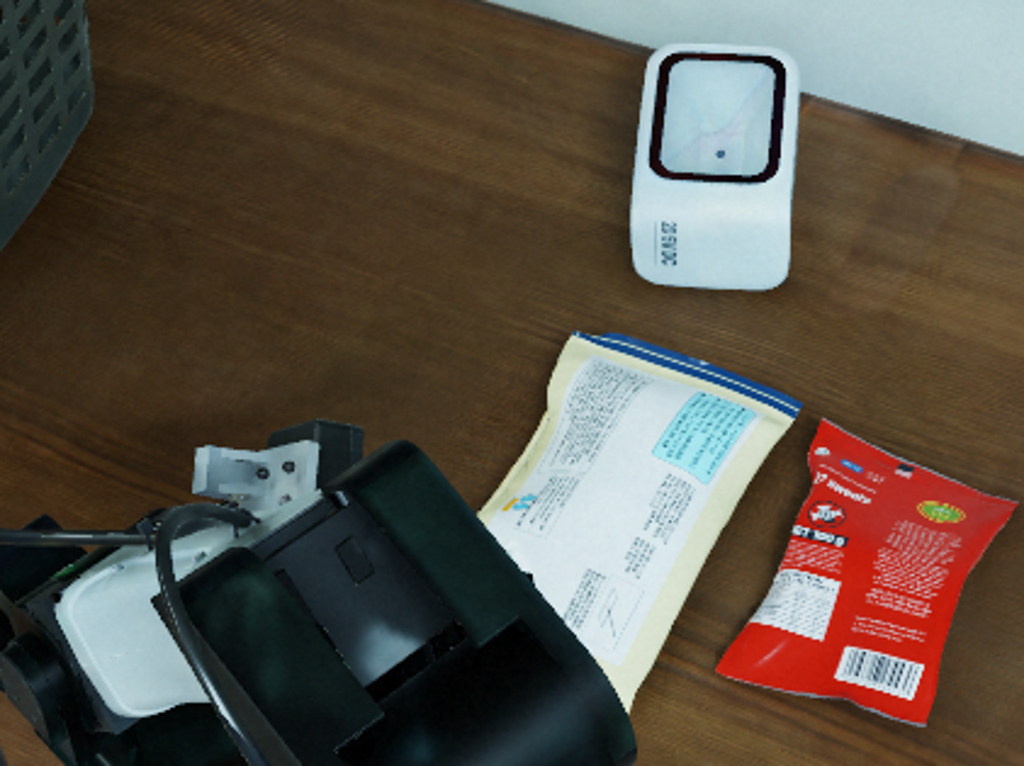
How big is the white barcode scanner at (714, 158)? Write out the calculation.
Real span ≈ 13.8 cm
Endpoints: (706, 286), (723, 44)
Span in pixels = √((723 - 706)² + (286 - 44)²) = 243 px
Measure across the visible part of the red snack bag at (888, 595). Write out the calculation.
Real span ≈ 9.0 cm
Endpoints: (786, 552), (950, 621)
Span in pixels = √((950 - 786)² + (621 - 552)²) = 178 px
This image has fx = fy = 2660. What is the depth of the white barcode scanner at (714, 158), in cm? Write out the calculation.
Depth = focal length × real span / span in pixels = 2660 × 13.8 / 243 = 151.1 cm
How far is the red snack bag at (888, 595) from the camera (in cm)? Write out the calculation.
Depth = focal length × real span / span in pixels = 2660 × 9.0 / 178 = 134.5 cm
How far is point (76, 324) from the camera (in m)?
1.50
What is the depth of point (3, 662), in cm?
98.6
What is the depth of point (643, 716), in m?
1.28
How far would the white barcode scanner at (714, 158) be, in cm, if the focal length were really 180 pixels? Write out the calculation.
Depth = focal length × real span / span in pixels = 180 × 13.8 / 243 = 10.2 cm
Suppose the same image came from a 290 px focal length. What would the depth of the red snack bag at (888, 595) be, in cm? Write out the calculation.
Depth = focal length × real span / span in pixels = 290 × 9.0 / 178 = 14.7 cm
